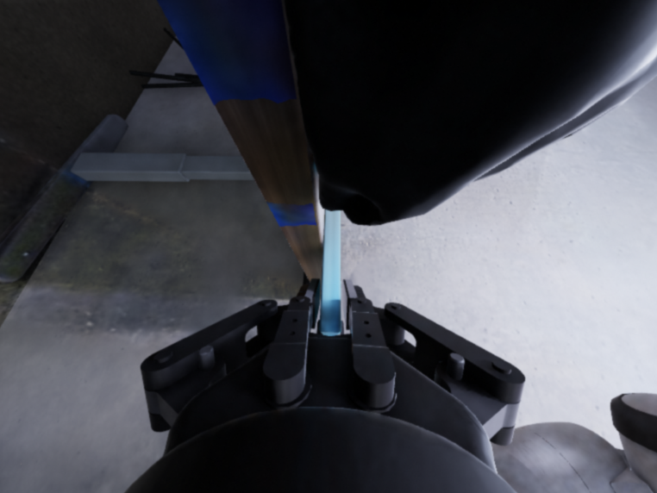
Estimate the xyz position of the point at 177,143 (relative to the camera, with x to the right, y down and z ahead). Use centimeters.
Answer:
(-58.8, -40.5, 76.7)

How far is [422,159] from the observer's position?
0.03 m

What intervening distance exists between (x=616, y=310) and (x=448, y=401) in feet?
2.86

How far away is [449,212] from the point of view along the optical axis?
25.03 inches

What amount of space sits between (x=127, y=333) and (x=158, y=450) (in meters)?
0.28

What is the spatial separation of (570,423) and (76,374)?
1032 millimetres

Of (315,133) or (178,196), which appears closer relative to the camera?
(315,133)

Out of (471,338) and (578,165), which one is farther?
(578,165)

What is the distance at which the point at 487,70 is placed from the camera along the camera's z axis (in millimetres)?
21

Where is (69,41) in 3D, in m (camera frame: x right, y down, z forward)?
(-0.851, -0.677, 0.647)

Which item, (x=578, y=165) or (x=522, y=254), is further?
(x=578, y=165)

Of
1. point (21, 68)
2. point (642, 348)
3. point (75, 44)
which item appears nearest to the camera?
point (642, 348)

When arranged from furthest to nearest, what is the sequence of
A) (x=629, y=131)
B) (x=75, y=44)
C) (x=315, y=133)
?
(x=629, y=131) → (x=75, y=44) → (x=315, y=133)

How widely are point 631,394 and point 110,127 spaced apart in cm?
150.0

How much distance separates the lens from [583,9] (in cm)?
1.7

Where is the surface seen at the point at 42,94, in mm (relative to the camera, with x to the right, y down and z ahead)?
(-856, -459, 591)

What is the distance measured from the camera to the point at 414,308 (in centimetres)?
52.6

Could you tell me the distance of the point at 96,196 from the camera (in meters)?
0.68

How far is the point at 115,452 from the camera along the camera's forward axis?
42.6cm

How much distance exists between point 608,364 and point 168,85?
176.4 centimetres

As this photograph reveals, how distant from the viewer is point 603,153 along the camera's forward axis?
2.349ft

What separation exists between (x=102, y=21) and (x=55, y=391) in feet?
4.06

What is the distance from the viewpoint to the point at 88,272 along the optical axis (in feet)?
1.89
